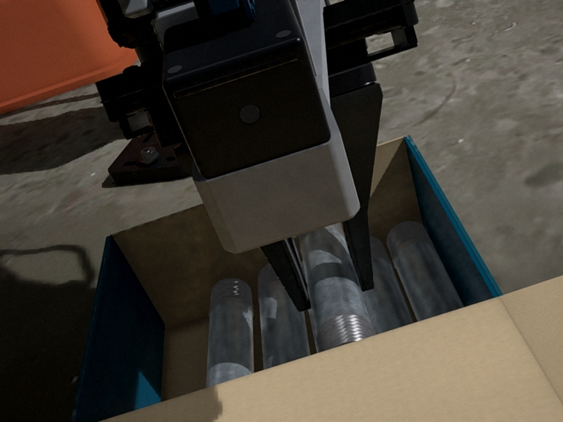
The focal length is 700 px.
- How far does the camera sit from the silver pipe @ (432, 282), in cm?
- Roughly 27.5 cm from the viewpoint.
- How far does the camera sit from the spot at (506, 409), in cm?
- Roughly 17.0 cm from the viewpoint.
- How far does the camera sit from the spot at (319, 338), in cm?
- Roughly 22.8 cm from the viewpoint.
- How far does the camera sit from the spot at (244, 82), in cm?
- Roughly 13.4 cm from the viewpoint.
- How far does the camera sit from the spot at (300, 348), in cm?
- Roughly 27.3 cm from the viewpoint.
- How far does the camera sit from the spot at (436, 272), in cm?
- Roughly 28.0 cm from the viewpoint.
